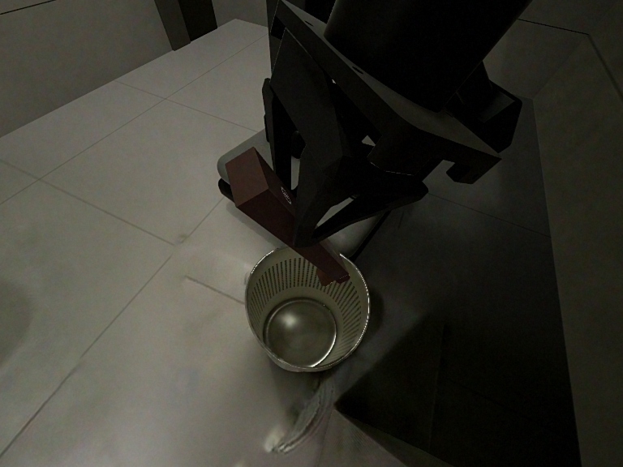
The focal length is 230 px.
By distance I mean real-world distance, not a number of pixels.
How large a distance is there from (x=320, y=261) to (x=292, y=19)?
0.153 metres

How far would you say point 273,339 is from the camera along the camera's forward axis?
23.51 inches

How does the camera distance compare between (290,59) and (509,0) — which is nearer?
(509,0)

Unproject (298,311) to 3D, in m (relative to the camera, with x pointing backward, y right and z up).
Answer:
(-0.637, -0.035, -0.215)

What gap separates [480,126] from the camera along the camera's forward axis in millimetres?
124

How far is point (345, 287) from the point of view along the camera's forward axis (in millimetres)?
477

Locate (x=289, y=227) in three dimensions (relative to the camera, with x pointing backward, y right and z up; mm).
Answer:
(-136, -13, 4)

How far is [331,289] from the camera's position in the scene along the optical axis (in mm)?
547

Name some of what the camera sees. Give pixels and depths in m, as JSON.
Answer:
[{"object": "long dark brown box", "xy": [257, 190], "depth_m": 0.106}]

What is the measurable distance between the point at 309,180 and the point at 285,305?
0.605m

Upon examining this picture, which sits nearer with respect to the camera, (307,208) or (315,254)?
(307,208)

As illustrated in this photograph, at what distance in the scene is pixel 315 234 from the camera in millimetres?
146

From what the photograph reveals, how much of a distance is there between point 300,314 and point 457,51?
0.630 meters

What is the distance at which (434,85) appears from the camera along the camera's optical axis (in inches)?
3.01

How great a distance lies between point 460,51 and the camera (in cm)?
7.0

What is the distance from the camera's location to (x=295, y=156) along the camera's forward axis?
656 mm

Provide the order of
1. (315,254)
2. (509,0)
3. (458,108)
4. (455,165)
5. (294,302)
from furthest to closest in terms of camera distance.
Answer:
(294,302) → (315,254) → (458,108) → (455,165) → (509,0)
